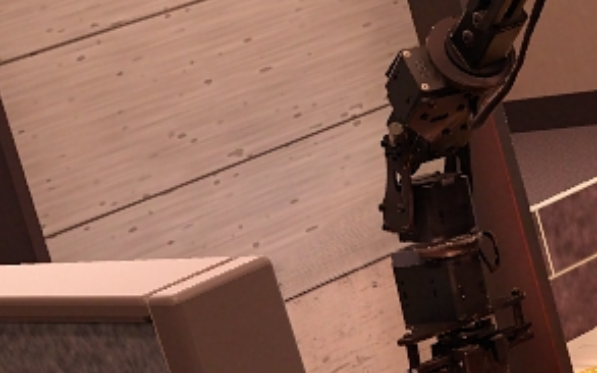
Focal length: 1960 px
In this image, the depth of the point at 426,257 is roughly 110.6 cm.
The picture puts the point at 265,323 at a depth of 66.6 cm.
Measured from the camera, the farther of the point at 190,329 and the point at 414,70 is the point at 414,70.
